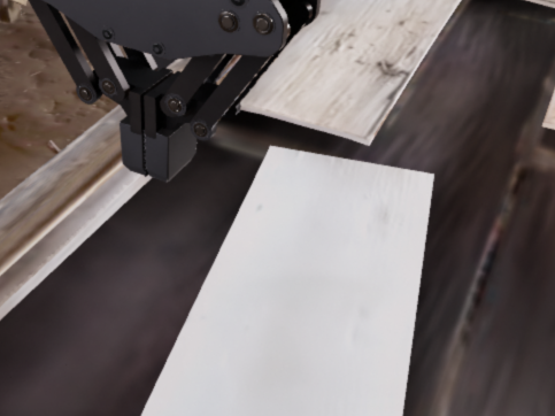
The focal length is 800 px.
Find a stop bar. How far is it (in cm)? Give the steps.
Position in the image: (5, 231)
Edges: (12, 189), (49, 230)
Size in pixels = sqrt((49 - 12)^2 + (230 - 189)^2) = 55 px
Real size: about 2.0 cm
Depth = focal length * real size / size in pixels = 800 * 2.0 / 55 = 29.1 cm
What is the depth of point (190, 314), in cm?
26.1
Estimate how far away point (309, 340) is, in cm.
25.6
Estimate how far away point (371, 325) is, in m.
0.263
